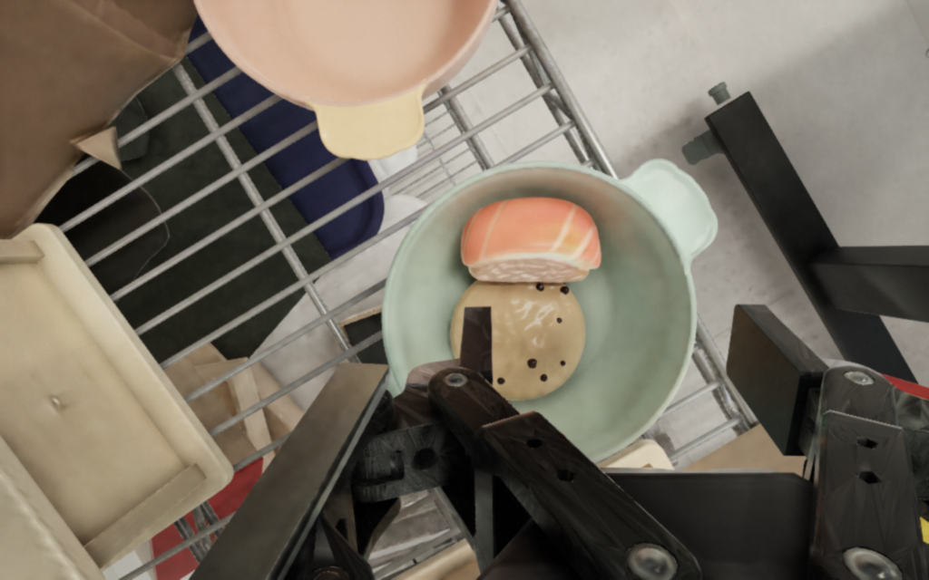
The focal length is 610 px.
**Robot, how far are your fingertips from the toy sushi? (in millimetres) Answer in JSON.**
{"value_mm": 79}

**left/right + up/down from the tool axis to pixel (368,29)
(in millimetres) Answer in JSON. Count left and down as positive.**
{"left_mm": 88, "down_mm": -80}

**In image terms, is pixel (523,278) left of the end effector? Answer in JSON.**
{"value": true}

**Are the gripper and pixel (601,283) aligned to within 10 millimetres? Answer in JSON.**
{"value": false}

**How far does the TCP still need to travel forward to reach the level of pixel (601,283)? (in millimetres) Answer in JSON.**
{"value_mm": 103}

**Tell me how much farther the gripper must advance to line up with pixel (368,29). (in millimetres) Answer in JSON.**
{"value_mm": 136}

